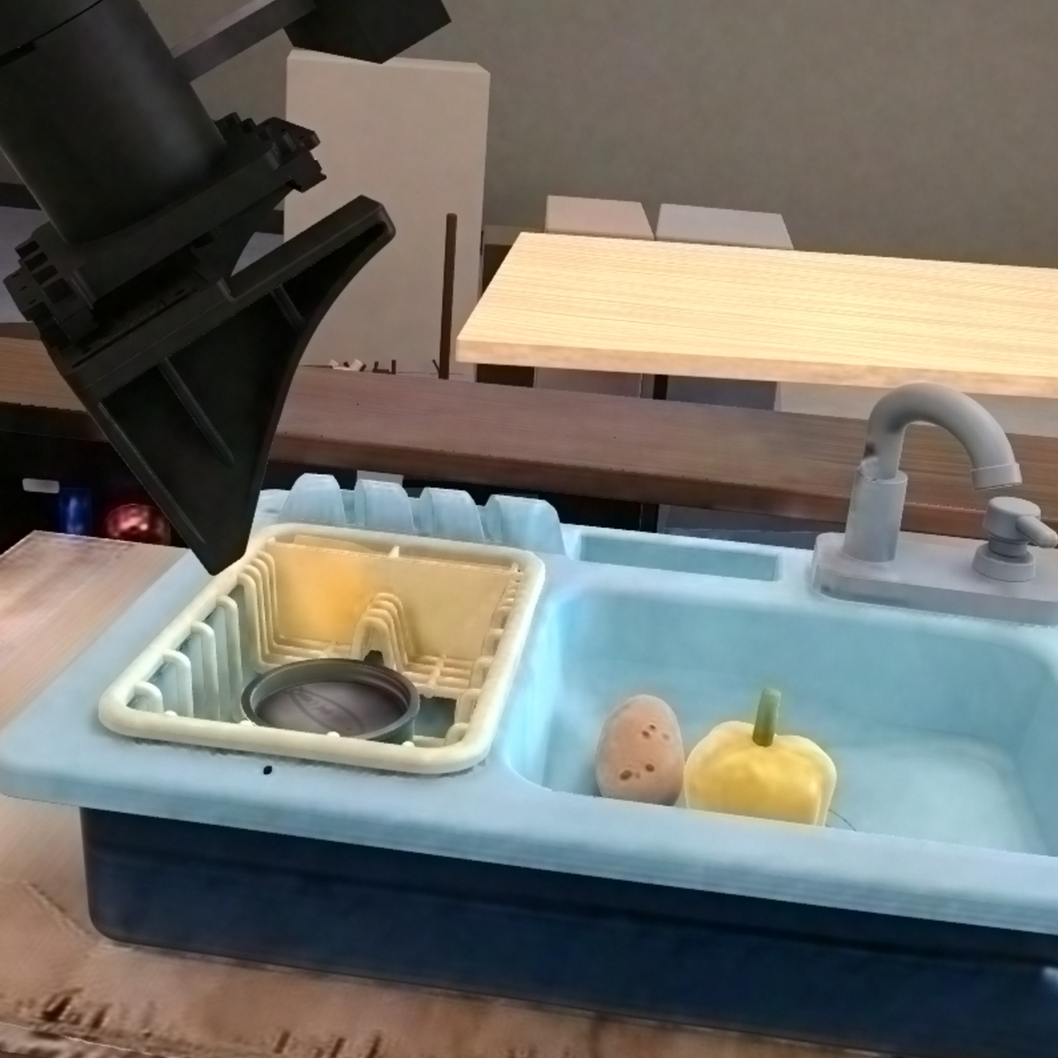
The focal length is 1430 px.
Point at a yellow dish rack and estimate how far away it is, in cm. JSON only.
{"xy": [392, 590], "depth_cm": 61.6}
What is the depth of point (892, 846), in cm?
44.3
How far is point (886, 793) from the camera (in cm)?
57.9
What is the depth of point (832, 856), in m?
0.436
